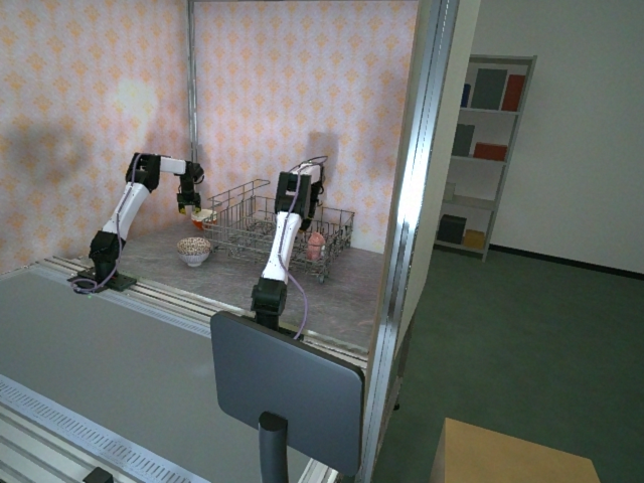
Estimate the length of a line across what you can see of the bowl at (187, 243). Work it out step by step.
Real size: about 11.6 cm
Edges: (177, 246), (210, 246)
Size in pixels = 210 - 177 = 33 px
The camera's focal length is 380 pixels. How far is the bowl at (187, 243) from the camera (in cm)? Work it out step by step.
Depth = focal length * real size / size in pixels = 380 * 11.6 / 33 = 133.6 cm
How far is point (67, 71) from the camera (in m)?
1.285
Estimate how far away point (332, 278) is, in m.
1.387
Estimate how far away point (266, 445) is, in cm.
37.5
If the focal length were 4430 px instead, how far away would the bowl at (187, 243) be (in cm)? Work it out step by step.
Depth = focal length * real size / size in pixels = 4430 * 11.6 / 33 = 1557.2 cm
